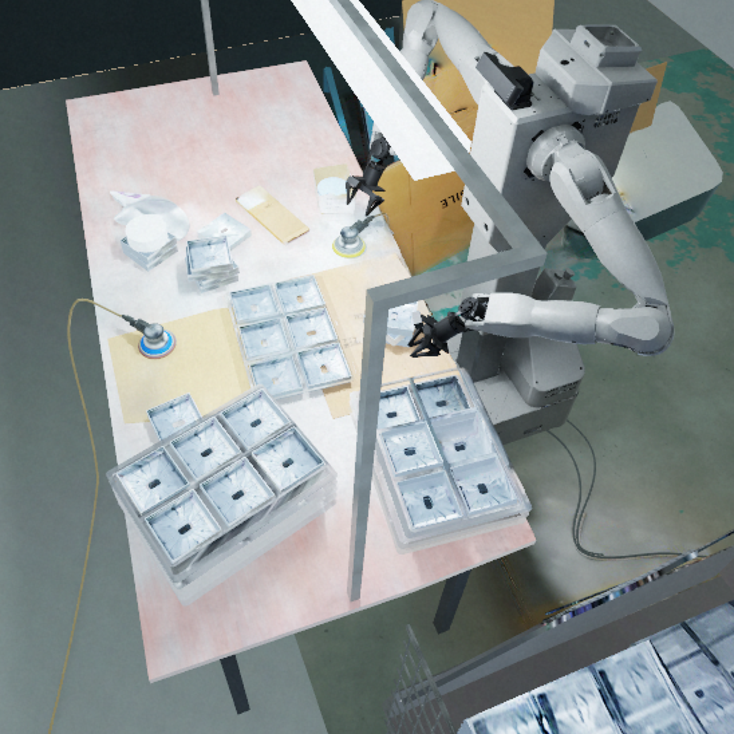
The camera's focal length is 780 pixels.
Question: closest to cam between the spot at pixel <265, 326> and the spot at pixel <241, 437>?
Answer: spot at pixel <241, 437>

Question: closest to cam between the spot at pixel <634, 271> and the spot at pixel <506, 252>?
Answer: spot at pixel <506, 252>

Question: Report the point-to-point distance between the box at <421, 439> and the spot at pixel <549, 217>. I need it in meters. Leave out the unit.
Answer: 0.76

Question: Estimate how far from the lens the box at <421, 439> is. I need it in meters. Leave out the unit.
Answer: 2.11

